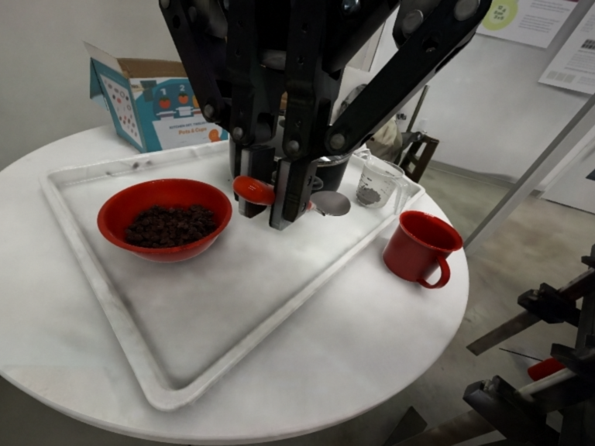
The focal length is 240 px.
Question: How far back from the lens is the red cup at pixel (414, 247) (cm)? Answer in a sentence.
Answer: The camera is separated from the red cup at pixel (414, 247) by 34.4 centimeters.

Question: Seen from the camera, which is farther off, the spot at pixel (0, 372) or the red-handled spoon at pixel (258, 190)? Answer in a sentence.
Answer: Between the red-handled spoon at pixel (258, 190) and the spot at pixel (0, 372), the one that lies farther from the camera is the spot at pixel (0, 372).

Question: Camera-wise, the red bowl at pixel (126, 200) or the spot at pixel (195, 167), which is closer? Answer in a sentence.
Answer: When the red bowl at pixel (126, 200) and the spot at pixel (195, 167) are compared by distance to the camera, the closer is the red bowl at pixel (126, 200).

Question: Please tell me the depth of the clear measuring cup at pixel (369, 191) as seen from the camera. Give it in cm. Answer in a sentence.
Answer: The clear measuring cup at pixel (369, 191) lies at roughly 49.5 centimeters from the camera.

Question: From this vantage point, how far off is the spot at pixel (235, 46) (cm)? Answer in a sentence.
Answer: The camera is separated from the spot at pixel (235, 46) by 9.0 centimeters.

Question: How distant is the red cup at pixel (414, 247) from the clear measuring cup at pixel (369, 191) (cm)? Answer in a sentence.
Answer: The Euclidean distance from the clear measuring cup at pixel (369, 191) to the red cup at pixel (414, 247) measures 18.2 centimeters.

